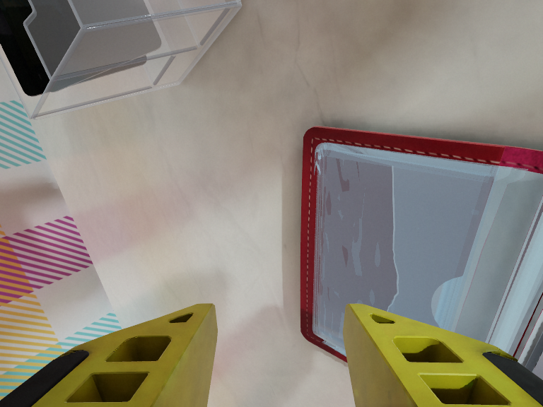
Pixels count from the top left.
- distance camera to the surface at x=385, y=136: 90 mm
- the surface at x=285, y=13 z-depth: 106 mm
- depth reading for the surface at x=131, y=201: 265 mm
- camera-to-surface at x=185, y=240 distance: 221 mm
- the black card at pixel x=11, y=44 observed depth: 129 mm
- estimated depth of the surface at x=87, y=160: 308 mm
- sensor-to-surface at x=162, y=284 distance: 286 mm
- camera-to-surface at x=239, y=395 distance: 255 mm
